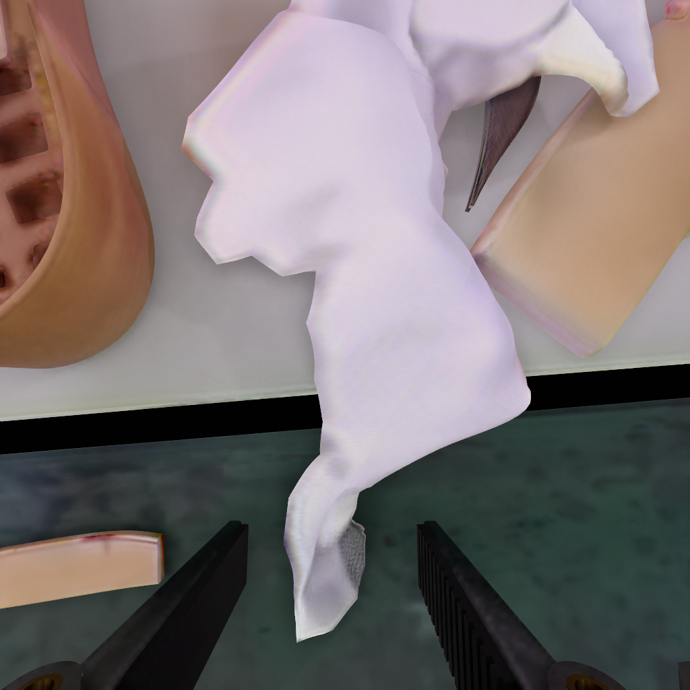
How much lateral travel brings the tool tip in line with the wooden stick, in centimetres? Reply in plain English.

I'd say 10.7 cm to the left.

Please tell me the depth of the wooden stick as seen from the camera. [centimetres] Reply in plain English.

12.9 cm, roughly.

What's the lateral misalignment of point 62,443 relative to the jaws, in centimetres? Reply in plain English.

Probably 12.3 cm to the left.

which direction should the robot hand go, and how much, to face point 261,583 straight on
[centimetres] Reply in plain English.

Shift it 3.0 cm to the left and 2.3 cm down.

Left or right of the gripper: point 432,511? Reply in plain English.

Right.

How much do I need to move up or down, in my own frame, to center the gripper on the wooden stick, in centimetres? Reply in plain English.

Nudge it 1.6 cm down.

